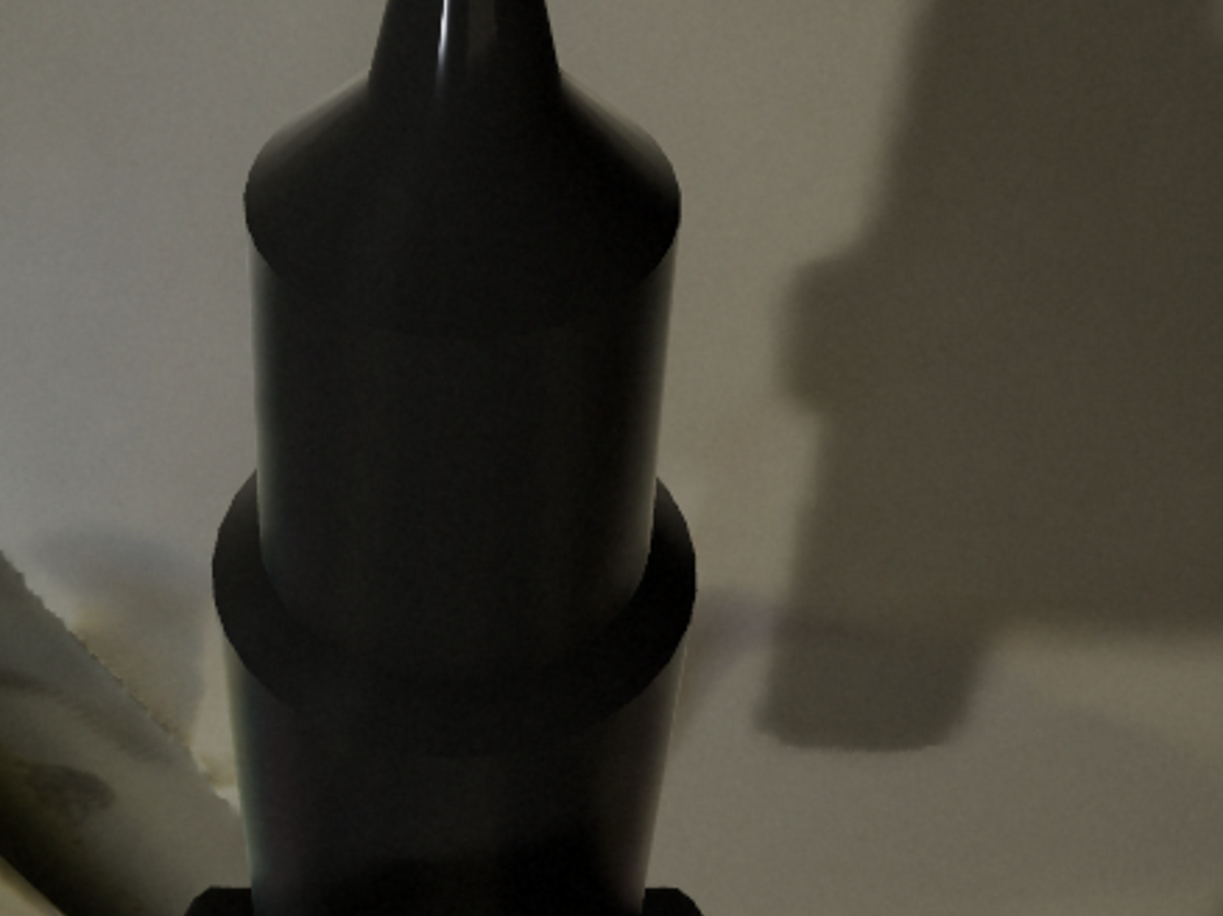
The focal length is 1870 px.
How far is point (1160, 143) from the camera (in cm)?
15.3
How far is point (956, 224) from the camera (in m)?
0.159
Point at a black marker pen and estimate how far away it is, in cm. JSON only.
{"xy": [453, 235], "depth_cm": 5.6}
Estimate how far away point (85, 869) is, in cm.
23.4
